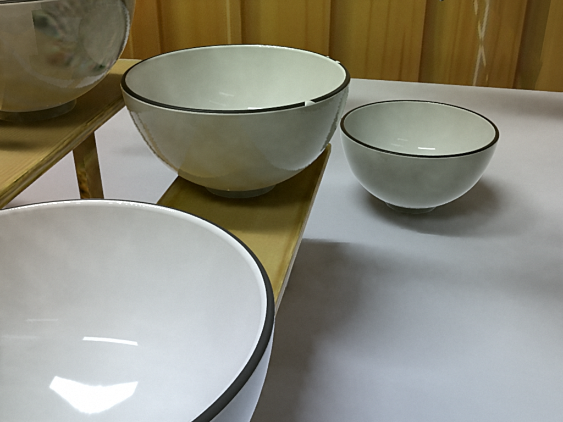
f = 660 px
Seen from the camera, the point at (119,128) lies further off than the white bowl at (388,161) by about 8 inches.
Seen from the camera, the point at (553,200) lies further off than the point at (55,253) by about 12 inches.
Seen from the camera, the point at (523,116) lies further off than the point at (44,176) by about 5 inches.
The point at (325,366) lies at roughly 14 inches from the camera.
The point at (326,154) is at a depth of 16 inches.
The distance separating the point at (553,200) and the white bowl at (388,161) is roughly 6 inches.
